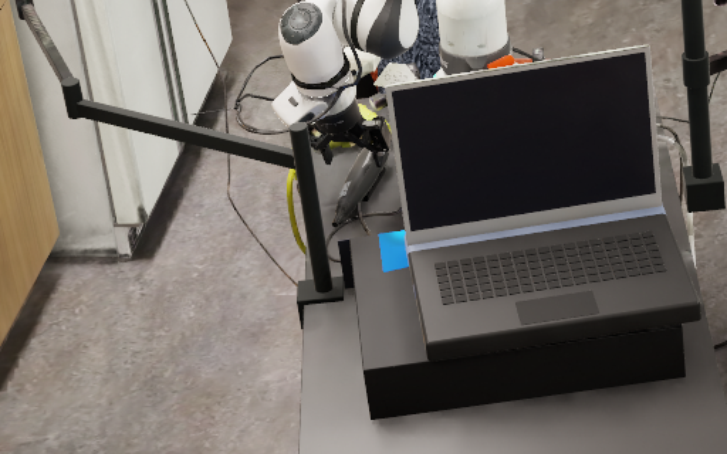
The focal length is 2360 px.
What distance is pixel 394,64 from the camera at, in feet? 13.2 feet
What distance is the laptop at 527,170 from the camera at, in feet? 11.2 feet
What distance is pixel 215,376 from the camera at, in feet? 15.7 feet
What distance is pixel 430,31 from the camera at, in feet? 14.0 feet
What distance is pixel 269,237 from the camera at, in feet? 17.1 feet
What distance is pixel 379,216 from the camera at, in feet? 12.5 feet
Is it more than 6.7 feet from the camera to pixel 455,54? yes
